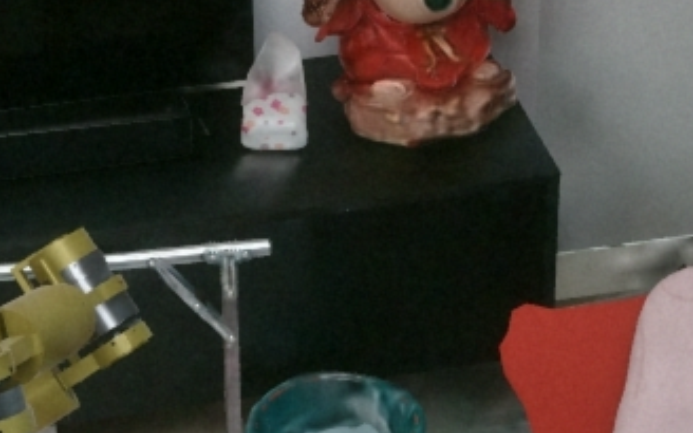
How far away does the black soundbar at (26, 155) sit from the point where this was shot, in m? Digits only.
4.24
Which has more distance from the camera: pixel (7, 398) or pixel (345, 328)?
pixel (345, 328)
Depth of pixel (64, 55) from the viewer, in m? Digits only.
4.31
How distant is the black soundbar at (26, 155) from pixel (476, 142), in m? Digits only.
0.70
Say the depth of pixel (343, 393). [m] Digits only.
4.34
Report the point-to-point distance between pixel (64, 55) and pixel (235, 159). [m] Digits only.
0.31
need distance pixel (7, 398) to pixel (125, 212)
[m] Digits only.
1.46
